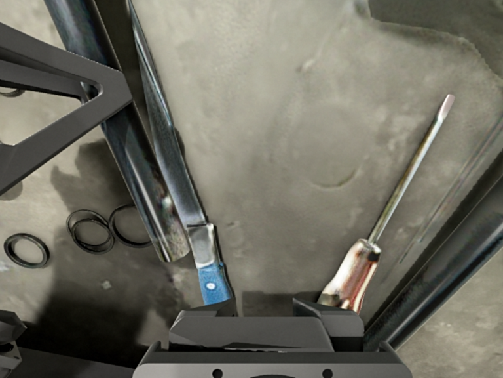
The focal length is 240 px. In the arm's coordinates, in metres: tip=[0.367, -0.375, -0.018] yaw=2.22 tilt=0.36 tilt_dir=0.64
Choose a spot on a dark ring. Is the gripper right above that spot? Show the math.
Dark ring: at (12, 257)
Spot straight below the gripper: (263, 267)
Offset right in the picture: about -0.230 m
Offset up in the picture: about 0.014 m
Picture right, in the arm's axes = (cos(yaw), sin(yaw)) = (cos(2.22), sin(2.22)) = (-0.605, 0.797)
Picture up, in the arm's axes = (-sin(yaw), cos(yaw)) = (-0.797, -0.605)
Move = offset right * picture right + offset up * picture up = -0.230 * (-0.605, 0.797) + 0.014 * (-0.797, -0.605) = (0.128, -0.192) m
Target = tip + move = (0.367, -0.375) + (0.128, -0.192) = (0.495, -0.567) m
Length of the move = sqrt(0.128^2 + (-0.192)^2) = 0.231 m
Lined up (within 0.02 m)? 0.231 >= 0.02, so no
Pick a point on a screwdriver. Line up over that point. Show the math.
Screwdriver: at (364, 256)
Spot straight below the gripper: (263, 267)
Offset right in the picture: about 0.081 m
Offset up in the picture: about 0.031 m
Picture right, in the arm's axes = (cos(yaw), sin(yaw)) = (cos(2.22), sin(2.22)) = (-0.605, 0.797)
Picture up, in the arm's axes = (-sin(yaw), cos(yaw)) = (-0.797, -0.605)
Move = offset right * picture right + offset up * picture up = 0.081 * (-0.605, 0.797) + 0.031 * (-0.797, -0.605) = (-0.074, 0.046) m
Target = tip + move = (0.367, -0.375) + (-0.074, 0.046) = (0.293, -0.329) m
Length of the move = sqrt((-0.074)^2 + 0.046^2) = 0.087 m
Lined up to begin with (within 0.02 m)? 0.087 >= 0.02, so no
